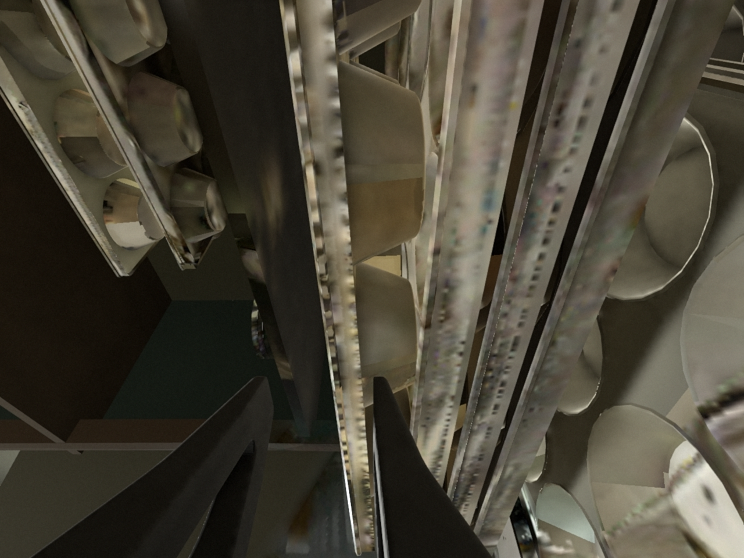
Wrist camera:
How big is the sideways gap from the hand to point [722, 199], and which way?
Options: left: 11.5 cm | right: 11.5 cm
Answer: right: 11.5 cm
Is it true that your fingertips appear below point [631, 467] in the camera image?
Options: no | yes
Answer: no
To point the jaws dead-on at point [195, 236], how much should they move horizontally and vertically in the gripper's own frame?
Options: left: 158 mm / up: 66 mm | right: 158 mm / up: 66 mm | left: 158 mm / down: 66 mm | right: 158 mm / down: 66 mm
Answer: left: 158 mm / down: 66 mm
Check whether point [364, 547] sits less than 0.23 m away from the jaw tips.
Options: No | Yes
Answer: Yes
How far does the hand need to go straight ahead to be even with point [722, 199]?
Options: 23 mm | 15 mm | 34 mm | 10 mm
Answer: 34 mm
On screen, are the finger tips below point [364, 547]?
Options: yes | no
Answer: no
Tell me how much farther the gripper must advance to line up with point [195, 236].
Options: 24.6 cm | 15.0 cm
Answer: 24.6 cm
